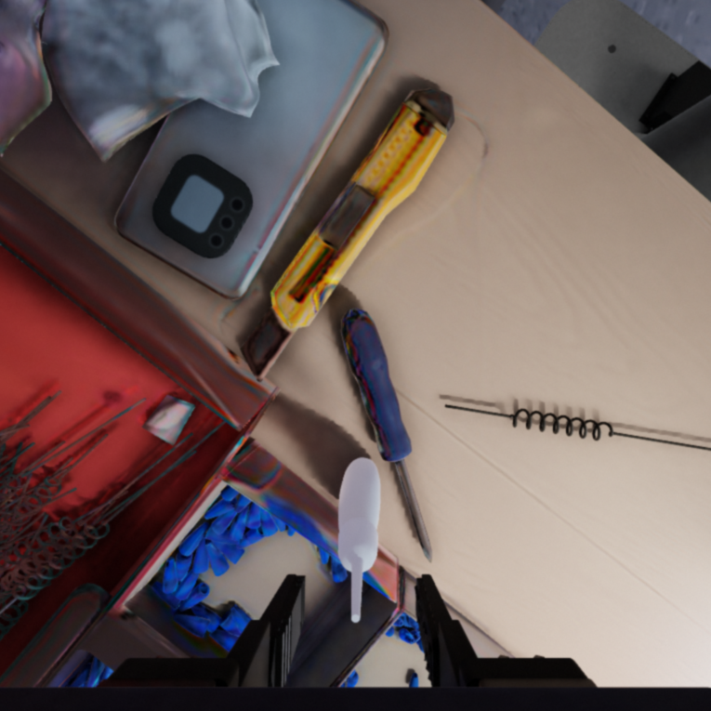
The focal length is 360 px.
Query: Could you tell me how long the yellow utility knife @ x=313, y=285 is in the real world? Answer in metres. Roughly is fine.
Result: It's 0.18 metres long.
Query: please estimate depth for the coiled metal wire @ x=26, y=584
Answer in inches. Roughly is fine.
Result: Looks like 8 inches.
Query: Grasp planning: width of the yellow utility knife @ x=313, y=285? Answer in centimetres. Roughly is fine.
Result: The yellow utility knife @ x=313, y=285: about 3 centimetres.
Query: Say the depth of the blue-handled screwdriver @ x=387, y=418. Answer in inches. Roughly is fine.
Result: Around 8 inches.
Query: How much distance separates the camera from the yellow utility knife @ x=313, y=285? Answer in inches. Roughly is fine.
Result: 8 inches from the camera.
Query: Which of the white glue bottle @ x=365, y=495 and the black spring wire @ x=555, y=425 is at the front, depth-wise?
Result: The nearer one is the white glue bottle.
